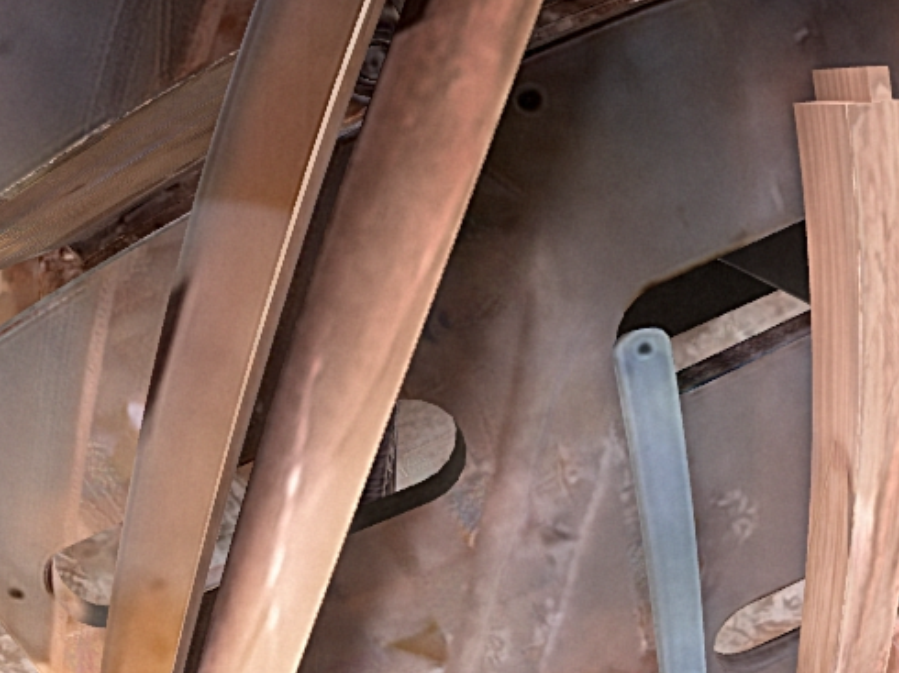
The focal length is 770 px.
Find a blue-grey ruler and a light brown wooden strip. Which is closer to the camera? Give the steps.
Blue-grey ruler: pixel (676, 591), depth ≈ 29.0 cm
Light brown wooden strip: pixel (439, 70), depth ≈ 19.7 cm
Depths: 19.7 < 29.0
Closer: light brown wooden strip
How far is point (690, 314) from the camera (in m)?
1.022
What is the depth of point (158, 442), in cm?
21.1
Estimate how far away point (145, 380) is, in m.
0.264
